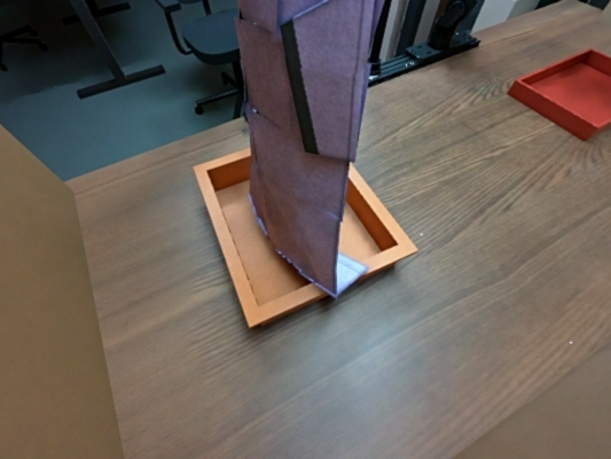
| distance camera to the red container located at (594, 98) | 77.2 cm |
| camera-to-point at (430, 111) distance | 75.7 cm |
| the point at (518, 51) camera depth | 90.6 cm |
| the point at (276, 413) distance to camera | 40.6 cm |
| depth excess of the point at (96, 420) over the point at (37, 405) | 7.3 cm |
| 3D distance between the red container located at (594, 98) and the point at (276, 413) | 106.0 cm |
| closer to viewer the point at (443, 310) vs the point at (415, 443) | the point at (415, 443) |
